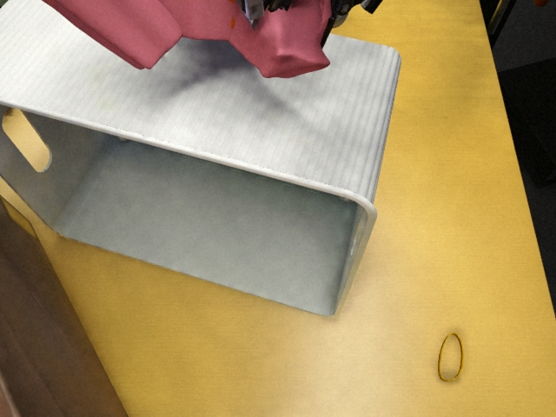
Give the depth of the point at (221, 347) relative to the camera.
A: 1144 mm
B: 2268 mm
C: 291 mm
D: 577 mm
D
Tell me how far it is between the point at (408, 233) and the point at (410, 121).
A: 277 mm
B: 178 mm
B
what's the real distance the point at (90, 206) to the point at (307, 29)
A: 208 mm
B: 457 mm
B
I want the one farther from the camera, the point at (36, 381) or the point at (408, 233).
A: the point at (36, 381)
B: the point at (408, 233)
B
Quick one: the point at (307, 29) or the point at (90, 206), which is farther out from the camera?
A: the point at (307, 29)
B: the point at (90, 206)
B
